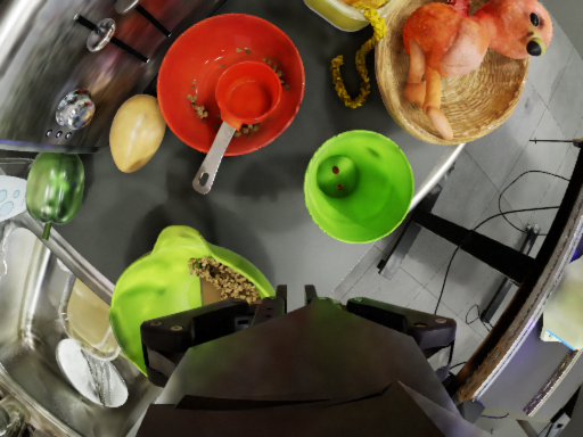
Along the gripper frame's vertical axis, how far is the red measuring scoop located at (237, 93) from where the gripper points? up 0.18 m
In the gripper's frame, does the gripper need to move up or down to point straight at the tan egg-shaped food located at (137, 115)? up
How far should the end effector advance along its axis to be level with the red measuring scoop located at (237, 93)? 0.09 m
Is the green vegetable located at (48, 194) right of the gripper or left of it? left
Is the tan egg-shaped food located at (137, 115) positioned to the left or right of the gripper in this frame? left
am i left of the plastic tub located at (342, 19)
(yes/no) yes
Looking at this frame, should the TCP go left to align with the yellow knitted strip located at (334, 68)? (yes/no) no
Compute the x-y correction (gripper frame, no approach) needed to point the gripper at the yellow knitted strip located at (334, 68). right 0.04 m, up 0.21 m
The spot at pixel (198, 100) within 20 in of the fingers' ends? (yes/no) yes
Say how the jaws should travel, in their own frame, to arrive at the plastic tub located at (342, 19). right 0.05 m, up 0.26 m, forward 0.06 m
